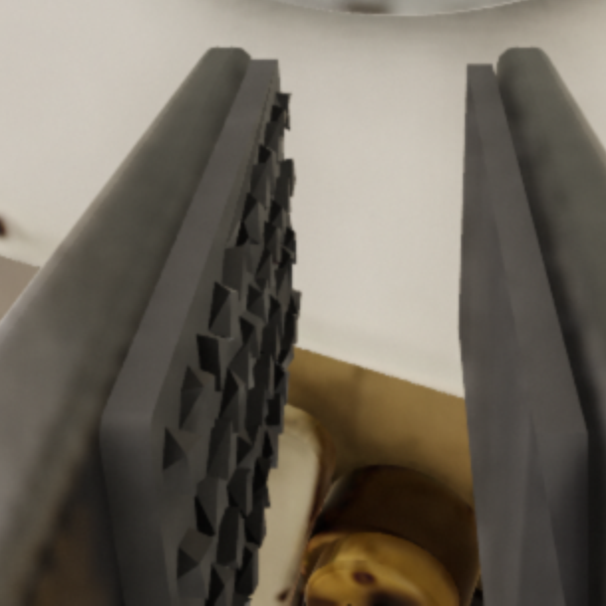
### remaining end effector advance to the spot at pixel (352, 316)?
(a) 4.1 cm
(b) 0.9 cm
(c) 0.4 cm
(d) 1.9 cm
a

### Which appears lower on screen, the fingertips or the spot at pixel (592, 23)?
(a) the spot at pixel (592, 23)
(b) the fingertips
b

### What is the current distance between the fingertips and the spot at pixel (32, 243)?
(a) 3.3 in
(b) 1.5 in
a

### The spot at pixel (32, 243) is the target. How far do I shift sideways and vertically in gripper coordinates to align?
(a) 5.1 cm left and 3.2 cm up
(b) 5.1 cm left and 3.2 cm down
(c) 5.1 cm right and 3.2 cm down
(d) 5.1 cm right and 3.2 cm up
b

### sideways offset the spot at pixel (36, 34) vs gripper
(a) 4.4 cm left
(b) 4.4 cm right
a

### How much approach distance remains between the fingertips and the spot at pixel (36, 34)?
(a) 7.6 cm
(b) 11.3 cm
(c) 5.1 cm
c

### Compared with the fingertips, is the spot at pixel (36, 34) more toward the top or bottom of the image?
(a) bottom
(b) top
b

